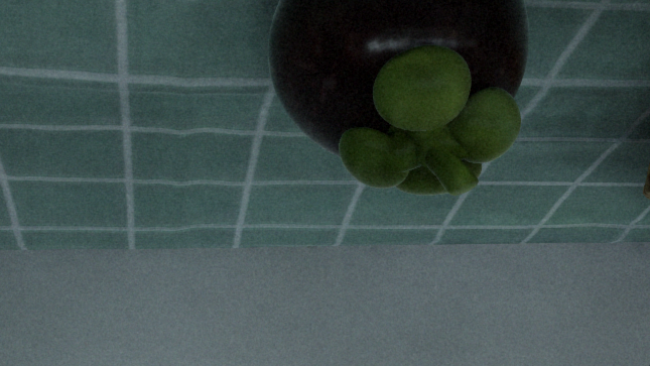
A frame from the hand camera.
I need to line up with the dark purple mangosteen fruit. How far sideways? Tell me briefly.
Answer: Maybe 20 mm to the right.
How far does the dark purple mangosteen fruit lie from the point of view of this shot? Answer in a sentence.
Answer: It's 185 mm away.
fingertips—pixel (521, 347) distance? Tell me briefly.
Answer: Roughly 295 mm.
